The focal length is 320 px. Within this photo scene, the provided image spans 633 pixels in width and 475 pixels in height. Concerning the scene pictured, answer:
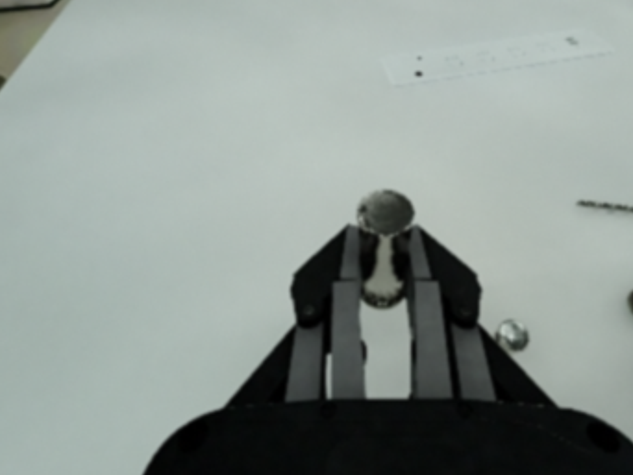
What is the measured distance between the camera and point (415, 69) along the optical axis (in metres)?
0.346

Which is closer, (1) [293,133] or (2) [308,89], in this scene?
(1) [293,133]

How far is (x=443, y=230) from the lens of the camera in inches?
9.60

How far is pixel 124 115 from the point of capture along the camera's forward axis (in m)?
0.375

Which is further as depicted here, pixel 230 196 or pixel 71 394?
pixel 230 196

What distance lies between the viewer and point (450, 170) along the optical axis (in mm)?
270

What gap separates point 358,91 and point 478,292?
0.305m

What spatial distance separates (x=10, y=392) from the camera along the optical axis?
9.65 inches

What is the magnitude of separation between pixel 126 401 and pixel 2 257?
6.53 inches

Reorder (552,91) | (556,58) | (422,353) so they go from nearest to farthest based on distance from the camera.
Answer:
(422,353) < (552,91) < (556,58)

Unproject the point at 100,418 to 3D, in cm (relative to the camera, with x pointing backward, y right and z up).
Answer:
(-22.7, -11.6, -9.8)

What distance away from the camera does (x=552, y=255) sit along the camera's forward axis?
21.8cm

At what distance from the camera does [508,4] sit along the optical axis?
0.403m

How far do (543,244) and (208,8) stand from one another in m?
0.565

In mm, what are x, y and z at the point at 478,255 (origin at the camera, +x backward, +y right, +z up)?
(-228, 123, -13)

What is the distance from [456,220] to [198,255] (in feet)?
0.659

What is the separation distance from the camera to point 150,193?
0.311m
